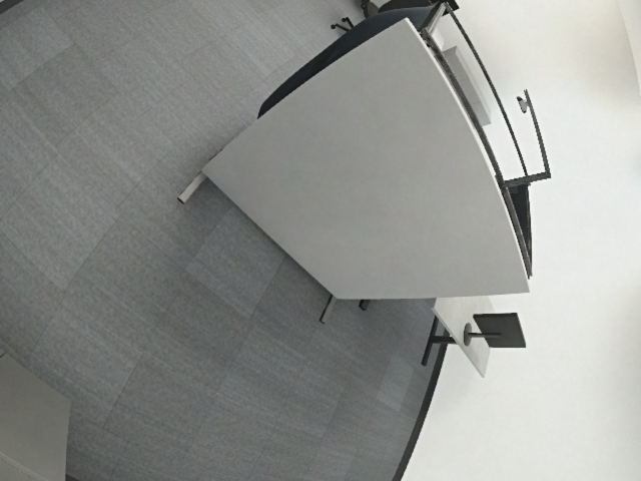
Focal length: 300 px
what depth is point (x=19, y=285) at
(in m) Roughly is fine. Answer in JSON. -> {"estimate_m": 0.9}
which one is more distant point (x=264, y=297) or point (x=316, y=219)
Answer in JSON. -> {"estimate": "point (x=264, y=297)"}
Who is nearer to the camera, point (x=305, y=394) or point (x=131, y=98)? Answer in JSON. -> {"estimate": "point (x=131, y=98)"}
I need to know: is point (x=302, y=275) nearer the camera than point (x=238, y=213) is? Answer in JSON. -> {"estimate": false}
